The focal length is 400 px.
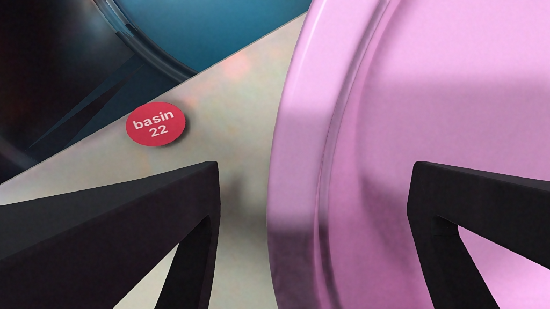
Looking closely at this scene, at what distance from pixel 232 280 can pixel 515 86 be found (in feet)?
0.488

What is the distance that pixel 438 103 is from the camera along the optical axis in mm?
153

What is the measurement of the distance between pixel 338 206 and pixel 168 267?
11.2 cm

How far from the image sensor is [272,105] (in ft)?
0.547

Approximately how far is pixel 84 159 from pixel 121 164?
0.052 feet

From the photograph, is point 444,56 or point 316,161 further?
point 444,56

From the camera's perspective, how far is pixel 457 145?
0.523 feet

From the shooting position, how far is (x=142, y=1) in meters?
0.356

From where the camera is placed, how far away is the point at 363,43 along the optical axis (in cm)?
8.5

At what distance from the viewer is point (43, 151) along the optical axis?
0.253m

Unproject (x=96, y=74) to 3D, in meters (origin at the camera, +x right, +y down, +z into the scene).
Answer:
(-0.140, -0.063, 0.317)

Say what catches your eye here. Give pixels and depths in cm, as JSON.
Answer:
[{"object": "small red sticker label", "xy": [152, 118], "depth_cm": 16.0}]

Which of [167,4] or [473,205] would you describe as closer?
[473,205]

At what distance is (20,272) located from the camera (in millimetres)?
26

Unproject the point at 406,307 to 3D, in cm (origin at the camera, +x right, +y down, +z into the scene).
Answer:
(5.2, 6.0, 15.9)

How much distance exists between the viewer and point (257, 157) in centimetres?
17.6

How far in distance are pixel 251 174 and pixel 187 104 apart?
0.134 feet

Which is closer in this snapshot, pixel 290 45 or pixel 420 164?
pixel 420 164
